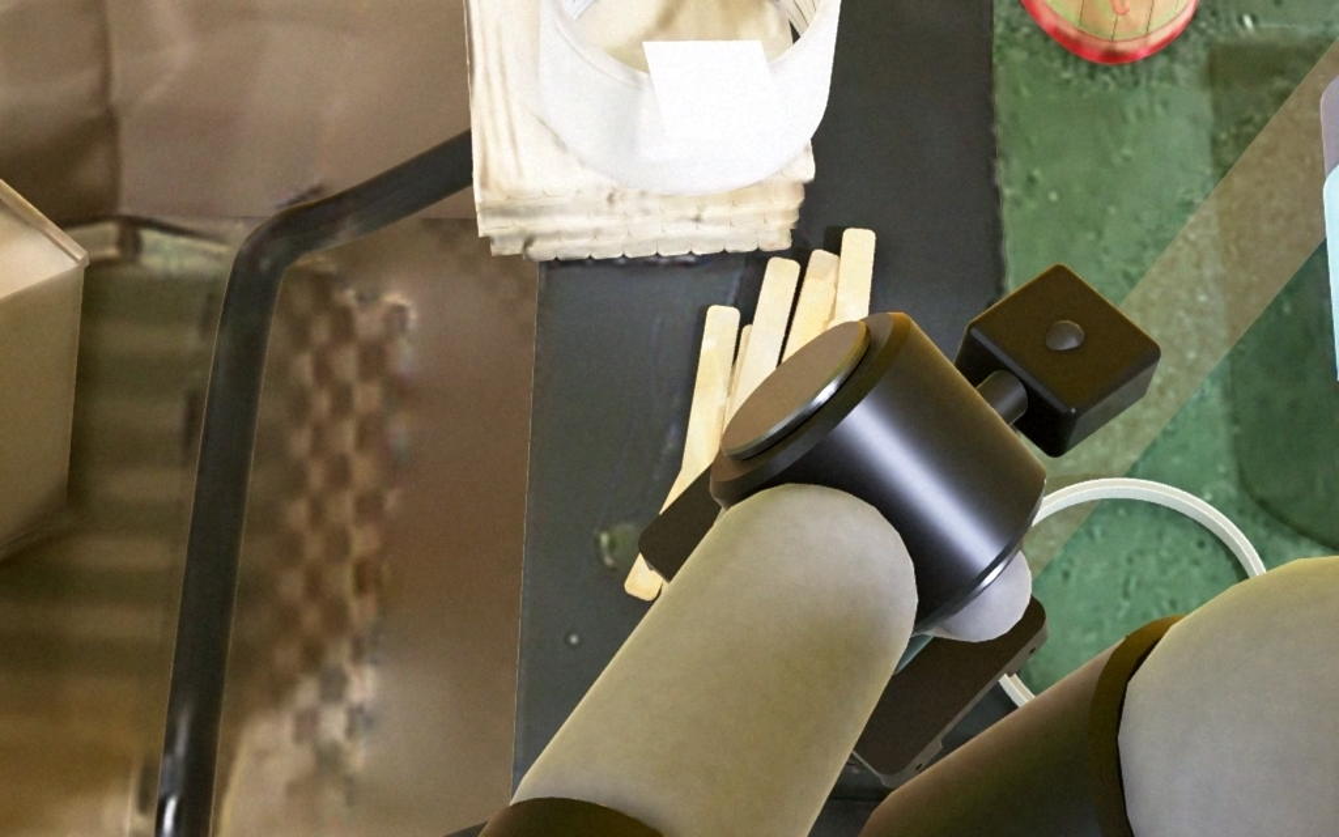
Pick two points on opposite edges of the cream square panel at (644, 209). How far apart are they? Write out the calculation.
Physical size ≈ 11.0 cm
Edge pixels: (478, 223), (804, 196)
Size in the image = √((804 - 478)² + (223 - 196)²) = 327 px
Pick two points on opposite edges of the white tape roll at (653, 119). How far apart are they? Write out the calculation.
Physical size ≈ 9.5 cm
Edge pixels: (542, 98), (827, 98)
Size in the image = 827 - 542 = 285 px
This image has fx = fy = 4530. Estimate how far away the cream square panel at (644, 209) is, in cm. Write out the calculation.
Distance from the camera = focal length × physical size / size in the image = 4530 × 11.0 / 327 = 152.4 cm
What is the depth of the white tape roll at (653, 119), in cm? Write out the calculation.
Distance from the camera = focal length × physical size / size in the image = 4530 × 9.5 / 285 = 151.0 cm
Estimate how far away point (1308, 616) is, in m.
0.670
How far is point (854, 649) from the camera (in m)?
1.029
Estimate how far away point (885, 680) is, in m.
1.047
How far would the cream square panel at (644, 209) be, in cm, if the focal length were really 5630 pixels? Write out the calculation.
Distance from the camera = focal length × physical size / size in the image = 5630 × 11.0 / 327 = 189.4 cm
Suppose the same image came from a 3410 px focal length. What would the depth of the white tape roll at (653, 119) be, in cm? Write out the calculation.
Distance from the camera = focal length × physical size / size in the image = 3410 × 9.5 / 285 = 113.7 cm
